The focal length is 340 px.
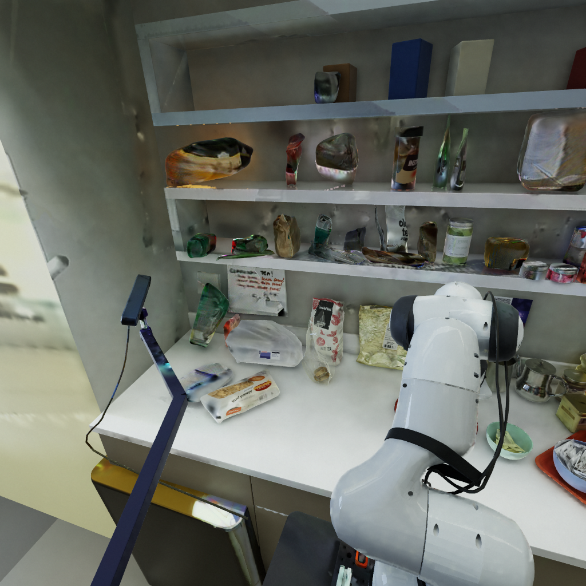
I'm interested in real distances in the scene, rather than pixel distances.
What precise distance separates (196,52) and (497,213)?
1.17m

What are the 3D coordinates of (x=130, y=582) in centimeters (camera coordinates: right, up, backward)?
(-72.8, -129.7, -153.3)

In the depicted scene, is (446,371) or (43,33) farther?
(43,33)

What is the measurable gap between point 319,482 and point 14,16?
145.5 centimetres

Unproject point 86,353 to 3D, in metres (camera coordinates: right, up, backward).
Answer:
(-0.698, -0.206, -1.160)

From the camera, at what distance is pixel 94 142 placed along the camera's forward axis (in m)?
1.11

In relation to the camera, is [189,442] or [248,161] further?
[248,161]

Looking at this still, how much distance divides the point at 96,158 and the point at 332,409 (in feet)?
3.82

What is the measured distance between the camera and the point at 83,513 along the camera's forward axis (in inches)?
66.06

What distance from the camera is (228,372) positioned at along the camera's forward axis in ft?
4.60

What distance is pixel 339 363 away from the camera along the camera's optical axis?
1.45m

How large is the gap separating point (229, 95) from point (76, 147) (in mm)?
541

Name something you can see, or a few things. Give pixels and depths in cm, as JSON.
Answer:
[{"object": "instant coffee jar", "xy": [409, 161], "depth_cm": 99.3}, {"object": "brown paper bag", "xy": [287, 244], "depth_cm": 119.6}, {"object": "translucent plastic bag", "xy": [276, 351], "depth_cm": 139.0}, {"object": "yellow-green tin", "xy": [568, 416], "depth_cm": 110.1}]

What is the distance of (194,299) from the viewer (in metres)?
1.68

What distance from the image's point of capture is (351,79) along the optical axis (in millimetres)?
1004

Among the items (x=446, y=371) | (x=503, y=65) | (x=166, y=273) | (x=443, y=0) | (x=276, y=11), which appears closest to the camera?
(x=446, y=371)

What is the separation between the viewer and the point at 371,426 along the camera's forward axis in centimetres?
114.7

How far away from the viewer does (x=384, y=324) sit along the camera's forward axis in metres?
1.39
